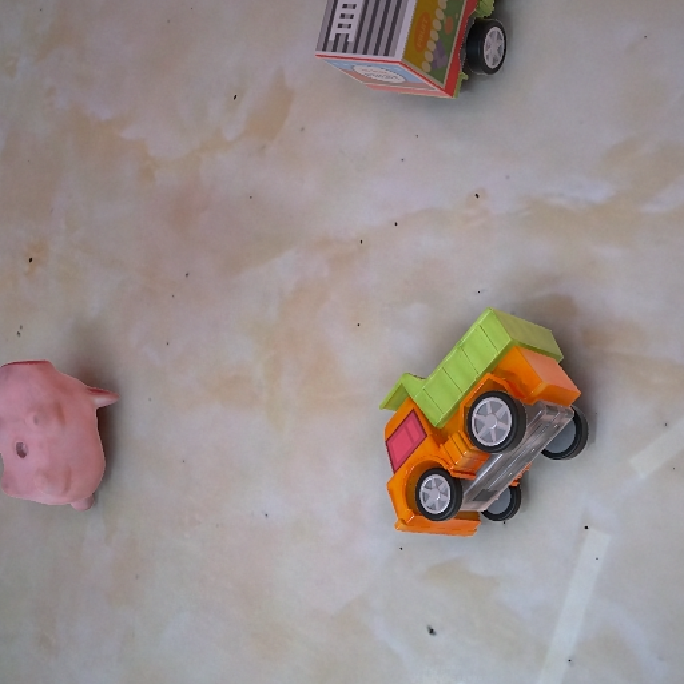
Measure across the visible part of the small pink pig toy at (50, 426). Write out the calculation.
True span ≈ 4.1 cm
Edge pixels: (35, 500), (62, 372)
Apparent span = √((62 - 35)² + (500 - 372)²) = 131 px
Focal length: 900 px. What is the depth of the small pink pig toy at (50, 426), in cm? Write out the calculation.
Depth = focal length × true span / apparent span = 900 × 4.1 / 131 = 28.2 cm
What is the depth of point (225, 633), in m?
0.261
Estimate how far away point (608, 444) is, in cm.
20.5
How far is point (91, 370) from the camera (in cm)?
30.0
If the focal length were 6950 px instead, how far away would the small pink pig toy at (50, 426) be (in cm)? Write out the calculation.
Depth = focal length × true span / apparent span = 6950 × 4.1 / 131 = 217.5 cm
